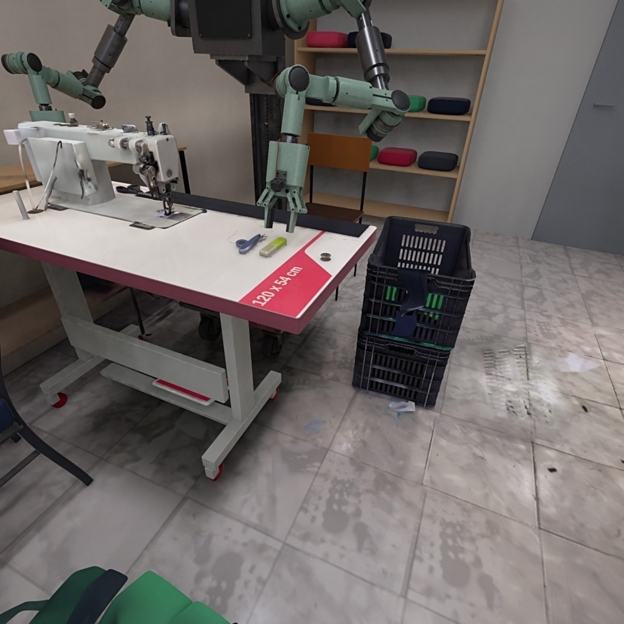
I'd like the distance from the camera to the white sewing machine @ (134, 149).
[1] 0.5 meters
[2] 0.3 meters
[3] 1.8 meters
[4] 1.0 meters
[4]
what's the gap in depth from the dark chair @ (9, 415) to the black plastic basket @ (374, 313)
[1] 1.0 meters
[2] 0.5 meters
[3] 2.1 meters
[2]
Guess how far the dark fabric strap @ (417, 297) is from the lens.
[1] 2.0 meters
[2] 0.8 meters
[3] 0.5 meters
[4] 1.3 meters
[4]
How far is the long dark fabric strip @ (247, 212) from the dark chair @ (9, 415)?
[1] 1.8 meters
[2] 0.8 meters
[2]
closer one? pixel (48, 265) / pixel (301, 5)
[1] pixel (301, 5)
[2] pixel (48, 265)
[1]
